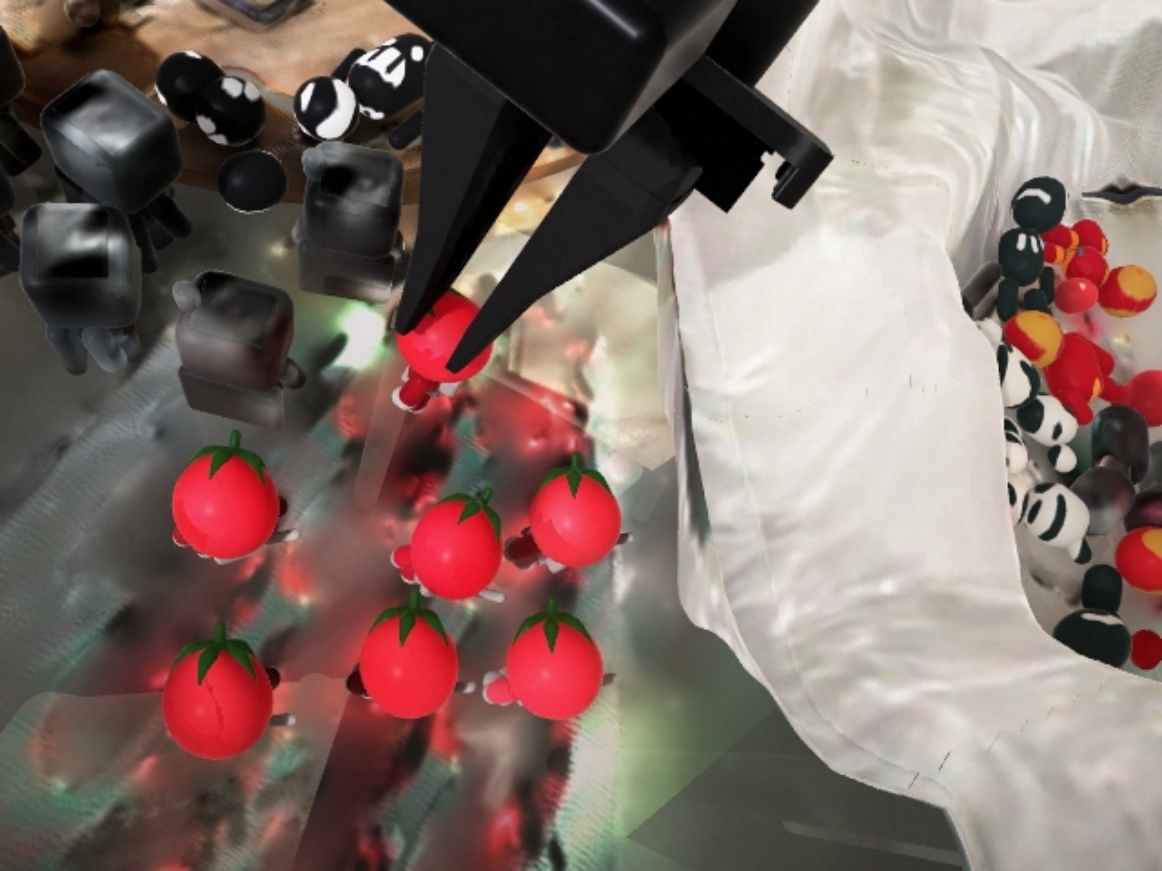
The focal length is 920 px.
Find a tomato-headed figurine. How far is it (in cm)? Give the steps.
Pixel: (204, 721)
Endpoints: (185, 647), (255, 743)
Apparent size = √((255 − 185)² + (743 − 647)²) = 119 px
Real size ≈ 2.8 cm
Distance from the camera = focal length × real size ÷ apparent size = 920 × 2.8 ÷ 119 = 21.6 cm
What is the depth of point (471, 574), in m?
0.24
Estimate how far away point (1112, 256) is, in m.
0.40
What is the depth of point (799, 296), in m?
0.32
